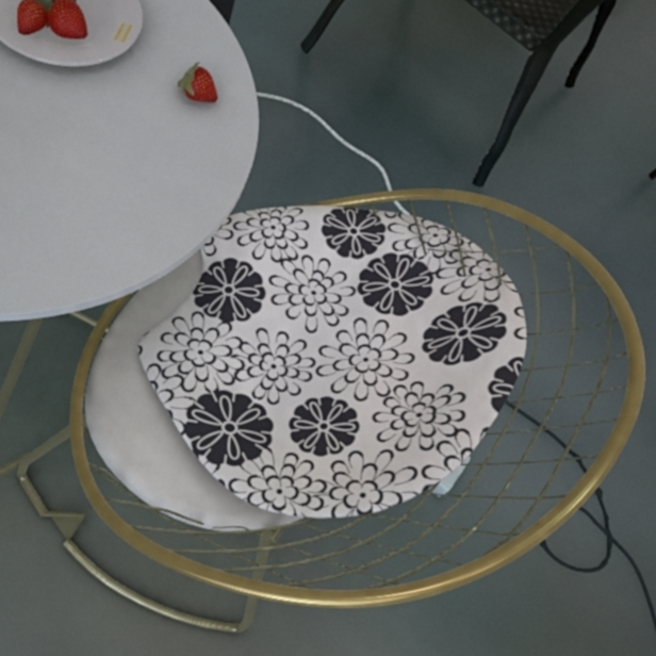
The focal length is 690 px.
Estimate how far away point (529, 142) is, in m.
1.824
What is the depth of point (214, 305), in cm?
81.6
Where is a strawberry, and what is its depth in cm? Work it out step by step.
Pixel: (37, 7)
Edge pixels: (17, 9), (47, 16)
Size in pixels = √((47 − 17)² + (16 − 9)²) = 31 px
True size ≈ 2.8 cm
Depth = focal length × true size / size in pixels = 690 × 2.8 / 31 = 62.3 cm
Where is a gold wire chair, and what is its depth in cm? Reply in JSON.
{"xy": [165, 556], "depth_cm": 56.6}
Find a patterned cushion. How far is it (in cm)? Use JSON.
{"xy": [297, 302], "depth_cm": 82.8}
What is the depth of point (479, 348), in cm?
72.7
